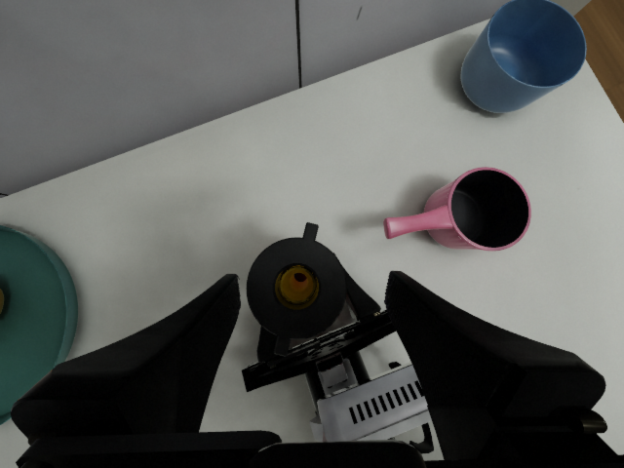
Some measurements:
proximity winner the pink saucepan located at (484,204) vs the collar located at (268,261): the collar
estimated depth of the surface at (304,431): 9.6 inches
the surface at (125,314) distance from the pink saucepan located at (484,204): 17.8 inches
depth to the blue bowl located at (518,53): 11.4 inches
the surface at (460,18)/the surface at (13,73) closer to camera: the surface at (13,73)
camera-to-surface at (604,413) distance: 10.0 inches
range to the surface at (420,124): 11.3 inches
